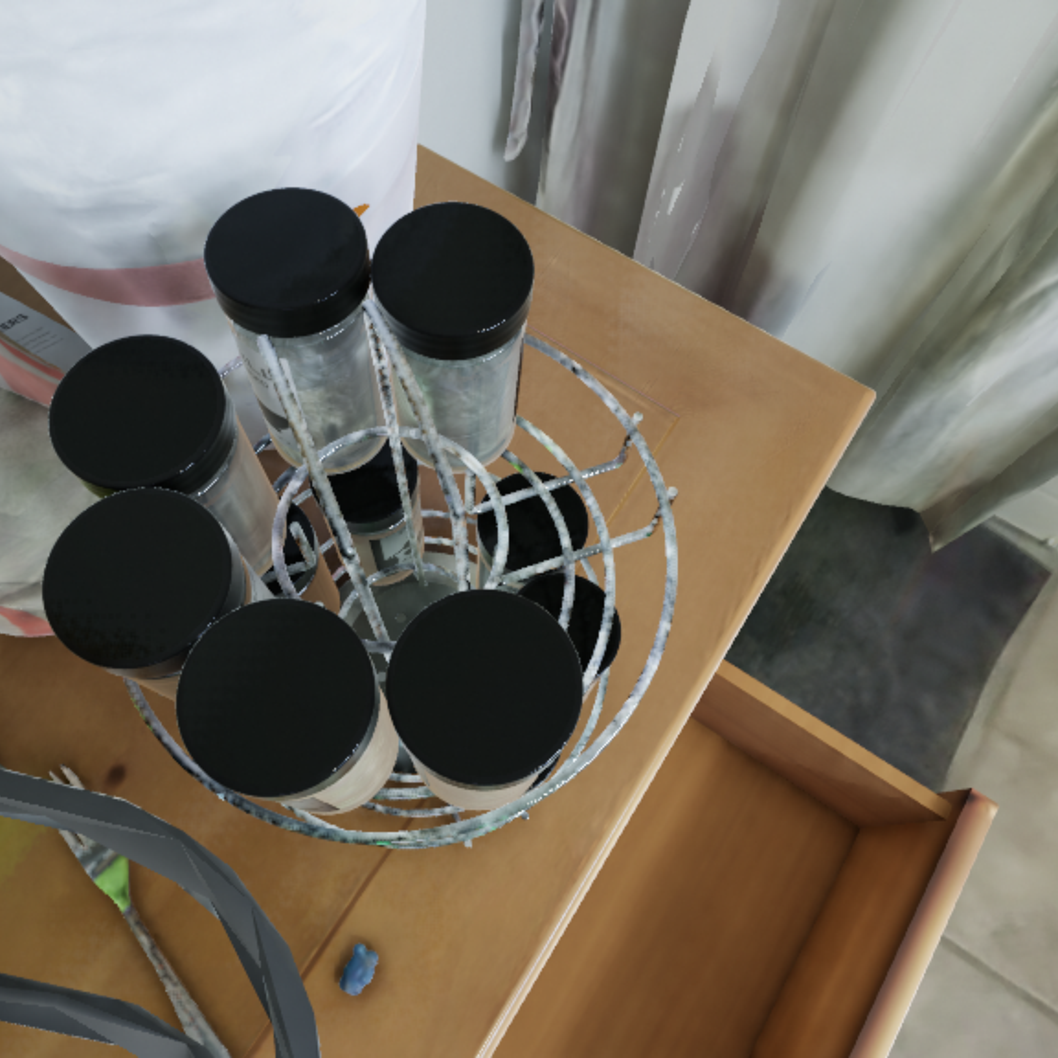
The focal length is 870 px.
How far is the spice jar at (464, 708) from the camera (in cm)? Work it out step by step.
Real size ≈ 4.5 cm
Edge pixels: (413, 760), (554, 619)
Size in pixels = √((554 − 413)² + (760 − 619)²) = 199 px
Distance from the camera = focal length × real size ÷ size in pixels = 870 × 4.5 ÷ 199 = 19.7 cm
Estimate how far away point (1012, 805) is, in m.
1.26
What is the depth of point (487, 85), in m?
1.07
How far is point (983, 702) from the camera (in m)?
1.32
